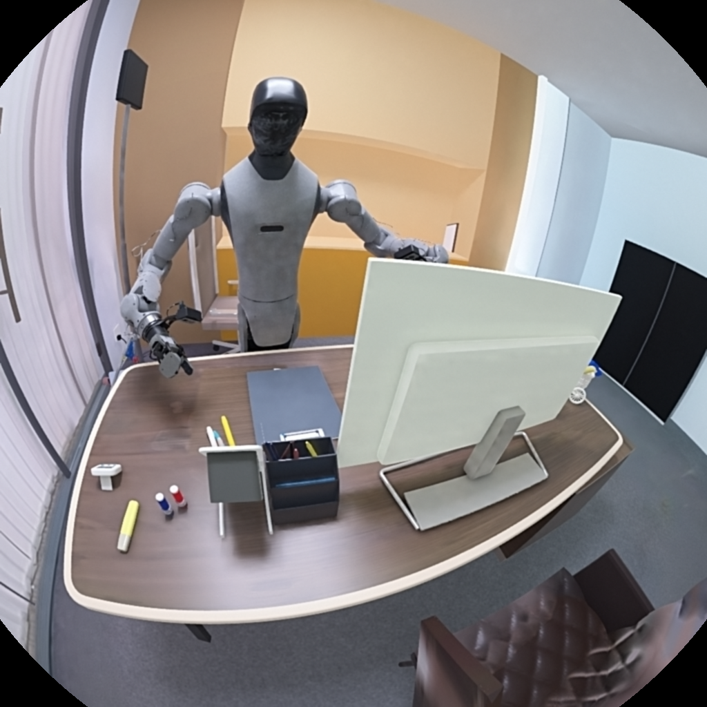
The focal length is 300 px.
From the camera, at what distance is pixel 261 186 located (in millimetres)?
743

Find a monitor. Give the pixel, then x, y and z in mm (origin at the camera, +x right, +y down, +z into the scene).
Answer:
(482,340), at (214, -21, 473)

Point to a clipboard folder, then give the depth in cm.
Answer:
(310, 395), 87.7 cm

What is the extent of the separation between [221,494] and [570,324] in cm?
74.6

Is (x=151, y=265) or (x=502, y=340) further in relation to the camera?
(x=151, y=265)

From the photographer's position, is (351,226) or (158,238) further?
(351,226)

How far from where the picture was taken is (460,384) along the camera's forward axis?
18.86 inches

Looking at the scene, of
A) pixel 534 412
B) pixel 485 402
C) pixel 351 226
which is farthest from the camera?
pixel 351 226

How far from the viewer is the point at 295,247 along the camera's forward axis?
910 mm

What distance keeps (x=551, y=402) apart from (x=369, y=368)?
0.530m

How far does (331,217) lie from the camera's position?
0.934 meters

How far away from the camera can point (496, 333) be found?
1.591ft

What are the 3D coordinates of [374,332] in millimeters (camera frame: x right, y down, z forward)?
(28, -28, 409)

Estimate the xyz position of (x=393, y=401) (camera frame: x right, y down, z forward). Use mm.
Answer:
(67, 79, 496)

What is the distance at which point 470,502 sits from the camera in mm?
602

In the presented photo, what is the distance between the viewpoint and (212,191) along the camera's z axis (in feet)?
2.517

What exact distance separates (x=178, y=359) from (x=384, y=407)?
0.468 m

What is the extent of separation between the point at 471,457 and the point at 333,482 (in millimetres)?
346

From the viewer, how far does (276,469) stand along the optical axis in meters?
0.503
